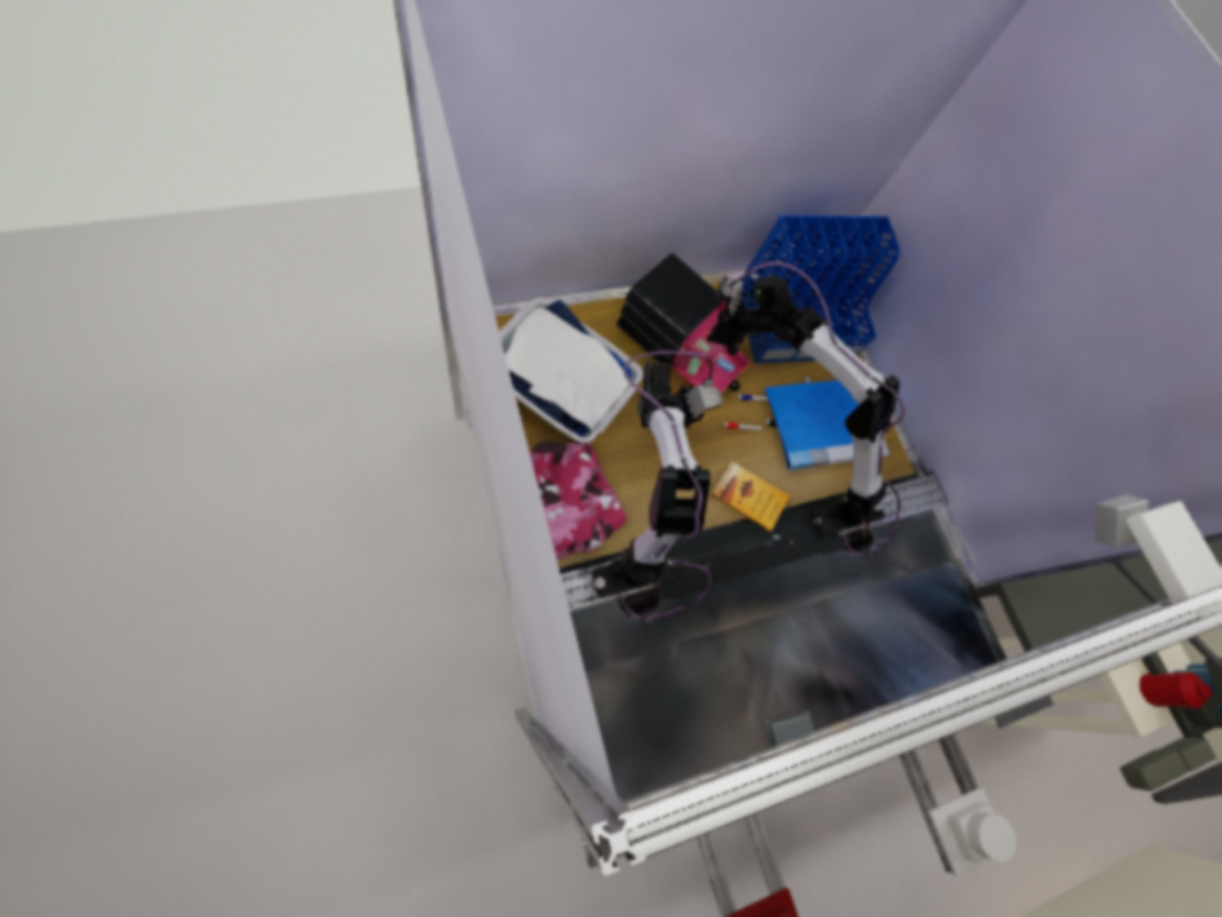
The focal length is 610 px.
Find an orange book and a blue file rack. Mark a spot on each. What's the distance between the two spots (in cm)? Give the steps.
Orange book: at (766, 499), depth ~ 158.5 cm
Blue file rack: at (802, 224), depth ~ 155.5 cm
Difference in the image plane ~ 70.5 cm
Depth difference = 158.5 - 155.5 = 3.0 cm
Distance = sqrt(difference in the image plane**2 + depth difference**2) = sqrt(70.5**2 + 3.0**2) = 70.6 cm
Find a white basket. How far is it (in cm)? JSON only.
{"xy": [627, 394], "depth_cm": 152.4}
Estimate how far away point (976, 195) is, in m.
1.414
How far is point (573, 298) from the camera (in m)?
1.741
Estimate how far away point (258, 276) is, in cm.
239.3
